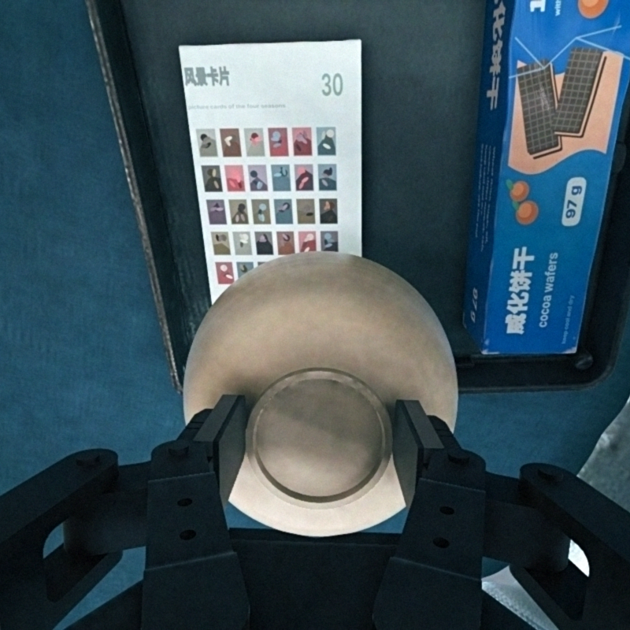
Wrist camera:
Prompt: Which way should you move, and how far in each direction, so you point directly at the blue cookie box near (543, 151)?
Response: right: 10.7 centimetres, then up: 10.0 centimetres

Prompt: Distance from the jaw tips to the blue cookie box near (543, 151) along the approach axis?
Response: 9.8 centimetres

